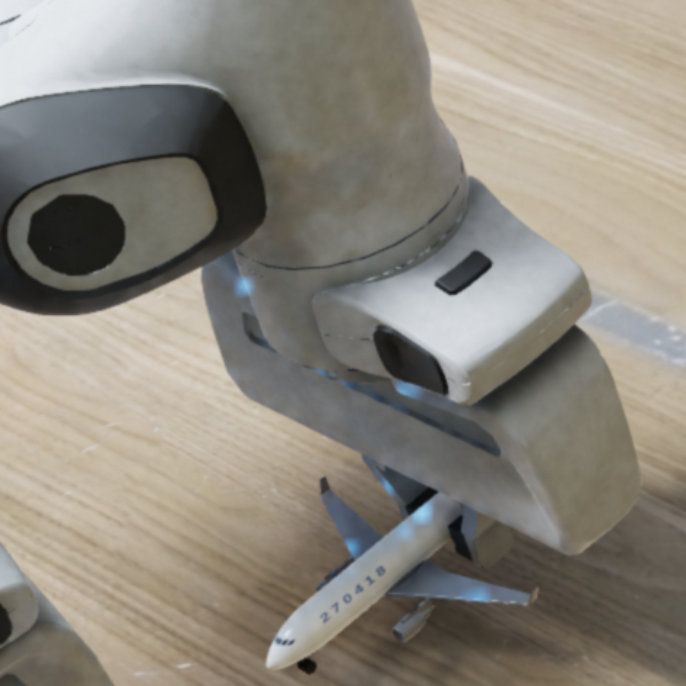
how far away is the toy plane @ x=394, y=559 from the camera in this shot
Use m. Reply in plain English.
Estimated at 1.14 m.
If you measured from the camera, would the spot at pixel x=556, y=175 or the spot at pixel x=425, y=647 be closer? Reply in plain English.
Pretty sure it's the spot at pixel x=425, y=647.
I want to know how far the toy plane @ x=394, y=559 is from the spot at pixel x=463, y=15. Use m. Reply in plain English.
I'd say 0.45 m.
Check whether the distance from the camera to the spot at pixel x=463, y=15 is below 0.6 m. Write 1 for yes and 0 for no.
0
What's the z-distance of the spot at pixel x=583, y=73 from the camera (m)? Reply in plain English.
Depth: 1.44 m.
Need to know the nearer one: the spot at pixel x=38, y=117 or the spot at pixel x=679, y=346. Reply in plain English.
the spot at pixel x=38, y=117
Distance of the spot at pixel x=556, y=175 relative to the spot at pixel x=583, y=73 (m)? Reply in plain English.
It's about 0.08 m.
From the spot at pixel x=425, y=647, how far is the spot at pixel x=225, y=286 (m)? Reply in plain English.
0.16 m
